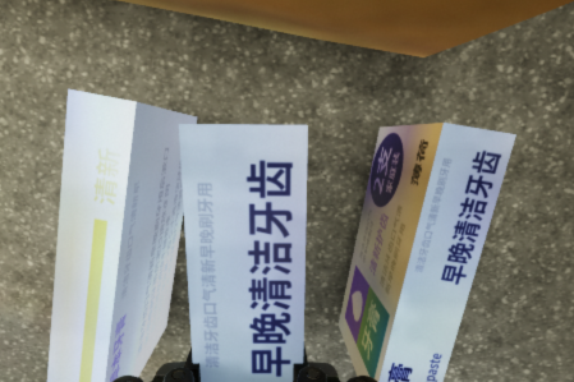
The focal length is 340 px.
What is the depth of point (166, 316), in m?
0.388
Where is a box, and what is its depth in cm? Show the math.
Location: (252, 225)
Edge pixels: (188, 283), (305, 283)
Span in pixels = 305 − 188 = 117 px
True span ≈ 4.9 cm
Distance = focal length × true span / span in pixels = 340 × 4.9 / 117 = 14.2 cm
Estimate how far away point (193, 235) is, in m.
0.136
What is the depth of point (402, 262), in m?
0.252
